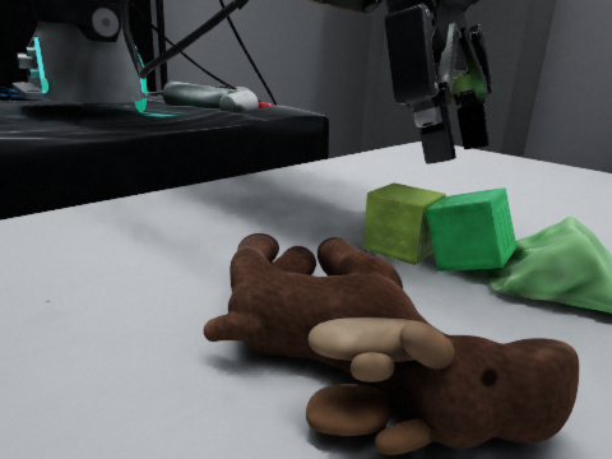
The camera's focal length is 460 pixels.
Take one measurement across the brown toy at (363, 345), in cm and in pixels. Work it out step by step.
Actual size ~ 17.2 cm
Edge pixels: (231, 284), (554, 435)
Apparent size = sqrt((554 - 231)**2 + (435 - 284)**2) = 357 px
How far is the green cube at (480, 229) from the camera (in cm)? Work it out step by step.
Actual size ~ 6.9 cm
Edge pixels: (432, 239), (512, 224)
Apparent size = sqrt((512 - 432)**2 + (239 - 224)**2) = 81 px
Depth = focal length * actual size / apparent size = 460 * 6.9 / 81 = 39.2 cm
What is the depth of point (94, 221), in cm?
43.9
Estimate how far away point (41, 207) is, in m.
0.494
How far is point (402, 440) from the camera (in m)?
0.191
